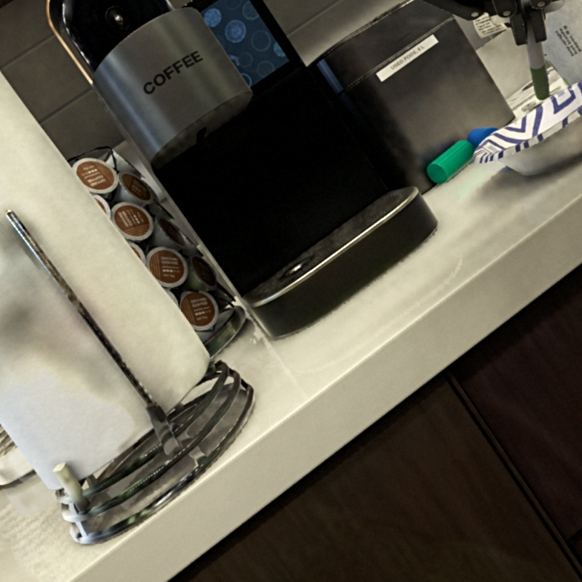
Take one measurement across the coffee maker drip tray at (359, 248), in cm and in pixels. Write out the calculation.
Real span ≈ 19.3 cm
Edges: (259, 323), (426, 203)
Apparent span = √((426 - 259)² + (323 - 203)²) = 206 px
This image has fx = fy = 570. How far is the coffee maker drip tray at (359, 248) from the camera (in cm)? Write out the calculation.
Depth = focal length · real span / apparent span = 570 · 19.3 / 206 = 53.4 cm
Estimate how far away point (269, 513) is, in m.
0.37
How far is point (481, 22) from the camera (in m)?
0.95
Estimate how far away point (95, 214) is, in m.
0.38
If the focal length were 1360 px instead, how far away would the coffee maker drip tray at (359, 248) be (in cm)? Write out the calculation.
Depth = focal length · real span / apparent span = 1360 · 19.3 / 206 = 127.4 cm
